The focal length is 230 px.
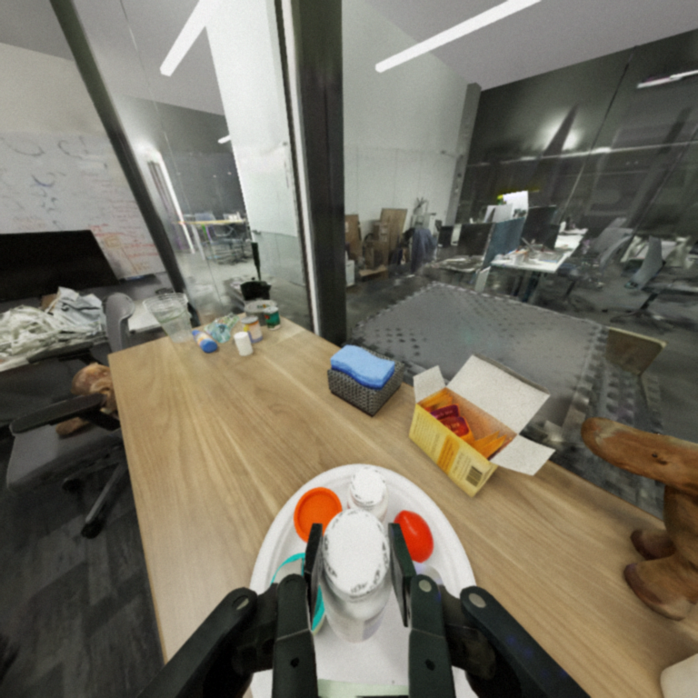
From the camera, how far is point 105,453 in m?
1.054

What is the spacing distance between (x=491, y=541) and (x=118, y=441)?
149.4cm

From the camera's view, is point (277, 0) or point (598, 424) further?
point (277, 0)

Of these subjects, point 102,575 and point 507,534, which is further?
point 102,575

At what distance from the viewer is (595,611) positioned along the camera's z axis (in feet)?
0.711

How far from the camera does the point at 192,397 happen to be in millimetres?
465

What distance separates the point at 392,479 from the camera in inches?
11.86

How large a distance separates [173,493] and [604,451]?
0.500 m

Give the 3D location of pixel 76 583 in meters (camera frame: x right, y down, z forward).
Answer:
(-1.203, 1.035, 1.004)

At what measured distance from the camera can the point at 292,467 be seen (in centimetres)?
33.9

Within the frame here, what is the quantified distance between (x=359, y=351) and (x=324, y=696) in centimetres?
39.7

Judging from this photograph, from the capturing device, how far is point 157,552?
25.8 cm

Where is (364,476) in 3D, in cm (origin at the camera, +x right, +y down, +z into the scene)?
(1.7, 13.7, 24.3)

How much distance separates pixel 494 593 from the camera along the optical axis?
0.747 feet

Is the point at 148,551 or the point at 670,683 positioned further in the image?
the point at 148,551

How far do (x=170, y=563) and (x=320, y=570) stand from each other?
9.81 inches

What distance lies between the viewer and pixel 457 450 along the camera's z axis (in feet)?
0.961
